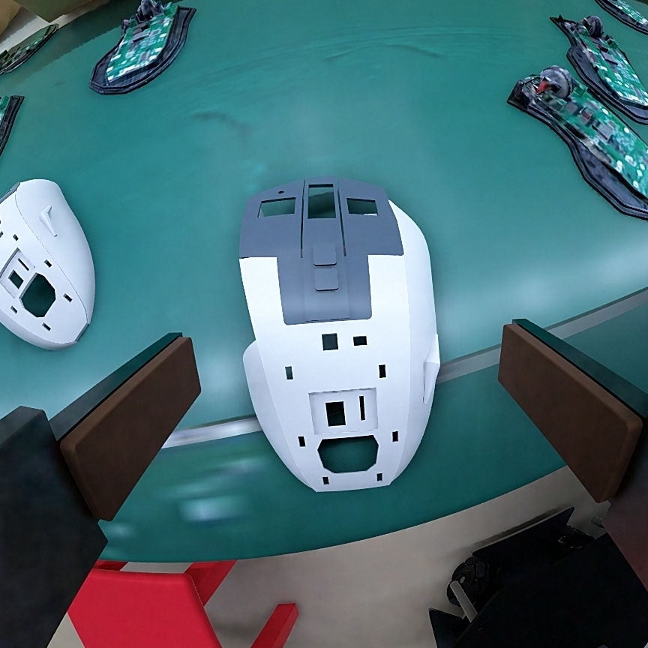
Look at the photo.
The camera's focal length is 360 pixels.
Tell me which of the white mouse shell at (380, 305) and the point at (553, 246) is more distant from the lens. Between the white mouse shell at (380, 305) and the point at (553, 246), the object deeper in the scene is the point at (553, 246).
Tell me which of the point at (363, 98) and the point at (391, 426) is more distant from the lens. Between the point at (363, 98) and the point at (391, 426), the object deeper in the scene is the point at (363, 98).
Tell me which of the point at (80, 10) and the point at (175, 230) is more distant from the lens. Between the point at (80, 10) and the point at (175, 230), the object deeper in the scene is the point at (80, 10).
